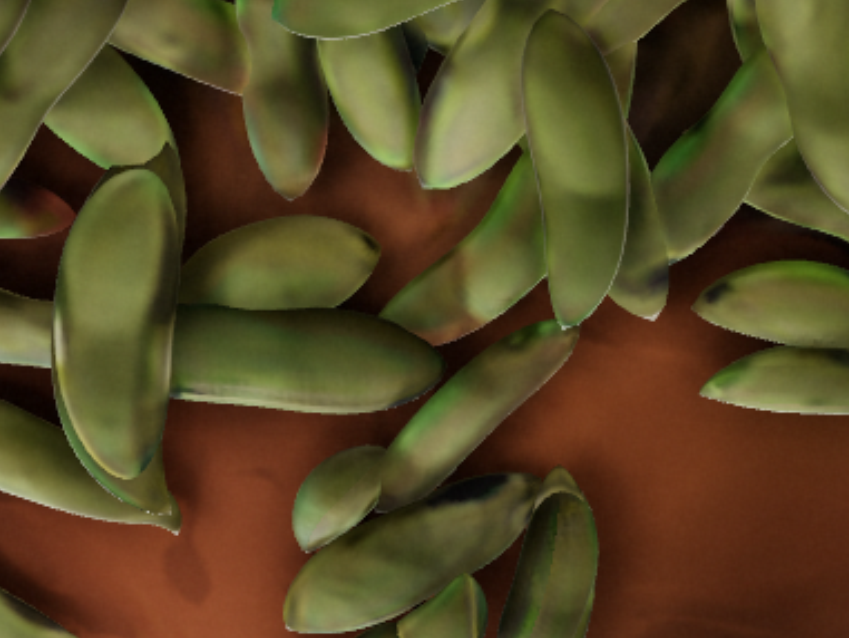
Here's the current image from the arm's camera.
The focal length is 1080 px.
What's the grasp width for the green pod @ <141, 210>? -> around 1.5 cm
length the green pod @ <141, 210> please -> around 4.2 cm
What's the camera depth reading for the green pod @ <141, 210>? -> around 12.9 cm
